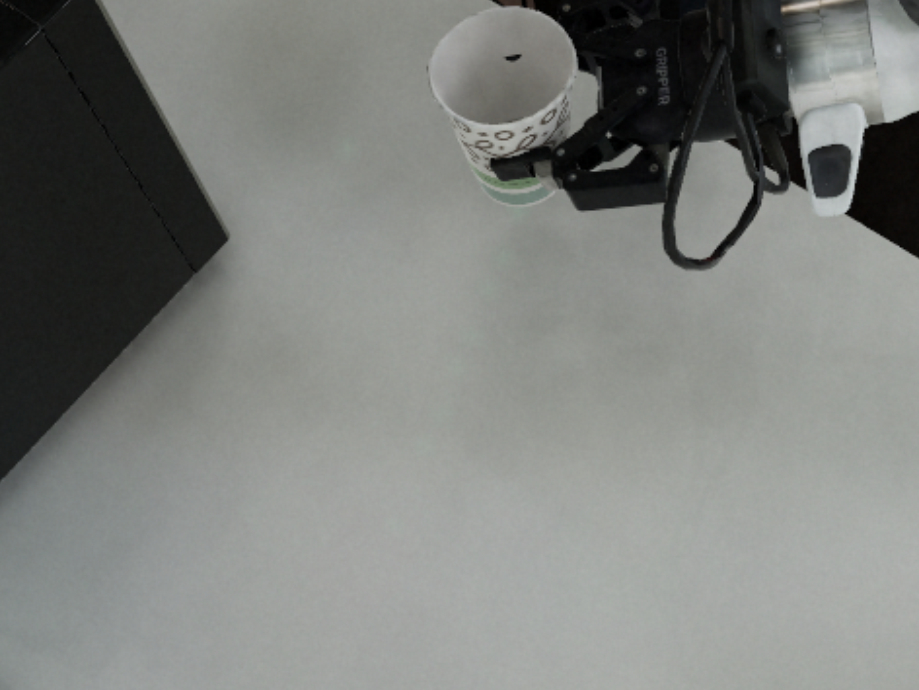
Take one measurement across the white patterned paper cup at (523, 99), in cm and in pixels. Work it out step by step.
True span: about 8.1 cm
Opposite edges: (455, 135), (577, 71)
Apparent span = sqrt((577 - 455)^2 + (135 - 71)^2) = 138 px
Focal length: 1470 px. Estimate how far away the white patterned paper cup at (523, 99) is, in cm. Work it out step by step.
Depth = focal length * true span / apparent span = 1470 * 8.1 / 138 = 86.3 cm
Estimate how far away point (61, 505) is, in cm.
96.2
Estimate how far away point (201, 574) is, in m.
0.93
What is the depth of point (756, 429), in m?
0.91
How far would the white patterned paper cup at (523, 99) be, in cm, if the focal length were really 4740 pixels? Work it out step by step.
Depth = focal length * true span / apparent span = 4740 * 8.1 / 138 = 278.2 cm
